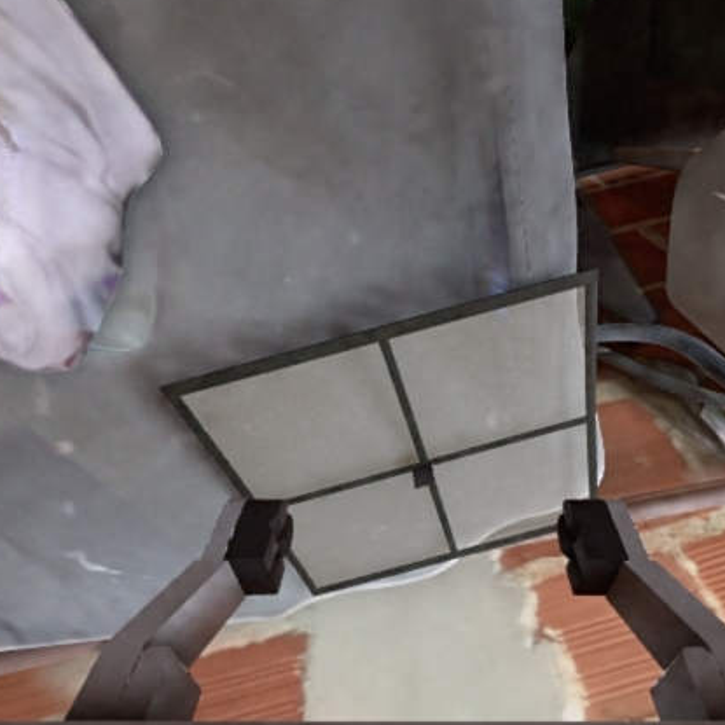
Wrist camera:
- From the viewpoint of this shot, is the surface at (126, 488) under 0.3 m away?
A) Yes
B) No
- B
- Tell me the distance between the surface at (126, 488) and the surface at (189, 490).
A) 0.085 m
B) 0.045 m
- B
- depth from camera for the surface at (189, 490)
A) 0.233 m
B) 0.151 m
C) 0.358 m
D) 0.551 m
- C
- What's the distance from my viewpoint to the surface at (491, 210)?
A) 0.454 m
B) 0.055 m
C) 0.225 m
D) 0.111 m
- C
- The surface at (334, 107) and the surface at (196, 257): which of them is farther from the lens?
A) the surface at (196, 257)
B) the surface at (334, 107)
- A
